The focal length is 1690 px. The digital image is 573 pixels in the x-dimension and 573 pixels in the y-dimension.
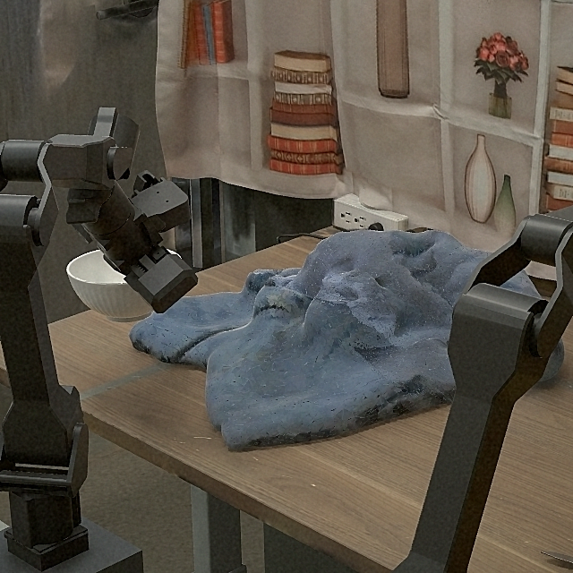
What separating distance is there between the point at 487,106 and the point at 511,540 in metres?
0.787

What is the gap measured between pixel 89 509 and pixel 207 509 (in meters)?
1.094

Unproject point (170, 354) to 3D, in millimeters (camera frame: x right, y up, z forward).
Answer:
(-149, -87, 2166)

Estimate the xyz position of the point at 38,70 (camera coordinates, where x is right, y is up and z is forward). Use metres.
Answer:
(-0.535, 0.467, 3.647)

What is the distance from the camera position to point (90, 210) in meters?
1.817

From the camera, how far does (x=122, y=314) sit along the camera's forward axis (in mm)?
2014

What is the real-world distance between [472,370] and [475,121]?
1053 mm

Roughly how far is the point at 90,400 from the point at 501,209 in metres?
0.667

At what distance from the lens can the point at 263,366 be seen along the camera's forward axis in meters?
2.059

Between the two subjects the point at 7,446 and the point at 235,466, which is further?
the point at 235,466

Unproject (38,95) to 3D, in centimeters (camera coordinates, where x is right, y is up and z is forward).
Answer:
(-53.9, 41.5, 366.3)

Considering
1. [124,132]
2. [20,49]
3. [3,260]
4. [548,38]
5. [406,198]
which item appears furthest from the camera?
[20,49]

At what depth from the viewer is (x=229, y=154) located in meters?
2.773

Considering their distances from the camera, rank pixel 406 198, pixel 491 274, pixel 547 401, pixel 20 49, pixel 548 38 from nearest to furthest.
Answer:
pixel 491 274, pixel 547 401, pixel 548 38, pixel 406 198, pixel 20 49

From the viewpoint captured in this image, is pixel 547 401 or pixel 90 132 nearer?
pixel 90 132

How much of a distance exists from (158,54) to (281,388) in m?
0.909

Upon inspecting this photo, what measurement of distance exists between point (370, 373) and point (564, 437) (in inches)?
9.46

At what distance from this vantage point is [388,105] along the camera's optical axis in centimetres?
247.8

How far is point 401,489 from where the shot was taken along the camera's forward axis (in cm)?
186.0

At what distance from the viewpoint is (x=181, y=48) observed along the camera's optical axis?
274.1 cm

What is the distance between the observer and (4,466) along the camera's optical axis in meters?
1.719

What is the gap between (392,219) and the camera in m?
2.526

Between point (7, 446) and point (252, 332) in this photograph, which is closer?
point (7, 446)
